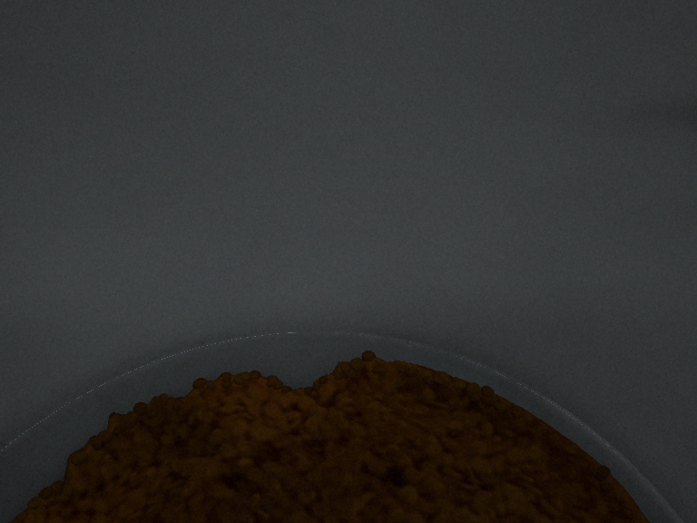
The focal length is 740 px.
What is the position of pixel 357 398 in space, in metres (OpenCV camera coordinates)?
(0.002, 0.037, 0.202)

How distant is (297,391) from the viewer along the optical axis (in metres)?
0.205

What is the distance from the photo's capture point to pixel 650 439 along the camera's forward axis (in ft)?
0.684

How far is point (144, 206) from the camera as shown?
0.287m

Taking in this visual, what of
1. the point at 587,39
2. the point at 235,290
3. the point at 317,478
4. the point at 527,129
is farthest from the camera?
the point at 587,39

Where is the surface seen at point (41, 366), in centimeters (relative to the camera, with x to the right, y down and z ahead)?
(-9.4, 3.2, 22.7)

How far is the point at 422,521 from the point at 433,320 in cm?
8.1

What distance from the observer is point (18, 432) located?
0.687ft

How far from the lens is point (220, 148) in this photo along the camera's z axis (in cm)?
31.7

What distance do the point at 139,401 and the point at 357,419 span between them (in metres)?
0.058

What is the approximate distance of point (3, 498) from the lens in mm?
176

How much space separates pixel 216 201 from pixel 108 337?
76 millimetres

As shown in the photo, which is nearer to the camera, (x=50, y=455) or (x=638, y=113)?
(x=50, y=455)

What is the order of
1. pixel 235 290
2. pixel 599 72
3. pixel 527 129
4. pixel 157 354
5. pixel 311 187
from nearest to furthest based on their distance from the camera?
1. pixel 157 354
2. pixel 235 290
3. pixel 311 187
4. pixel 527 129
5. pixel 599 72

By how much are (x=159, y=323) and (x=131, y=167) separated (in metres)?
0.092

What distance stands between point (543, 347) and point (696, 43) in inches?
9.75

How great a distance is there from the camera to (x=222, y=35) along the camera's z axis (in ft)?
1.303

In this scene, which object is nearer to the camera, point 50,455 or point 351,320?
point 50,455

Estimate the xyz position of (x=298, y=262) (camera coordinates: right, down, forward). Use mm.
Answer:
(-18, 0, 263)

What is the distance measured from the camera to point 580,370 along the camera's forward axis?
8.93 inches

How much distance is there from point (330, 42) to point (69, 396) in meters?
0.245

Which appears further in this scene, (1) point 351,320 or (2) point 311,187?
(2) point 311,187

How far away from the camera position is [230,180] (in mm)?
300
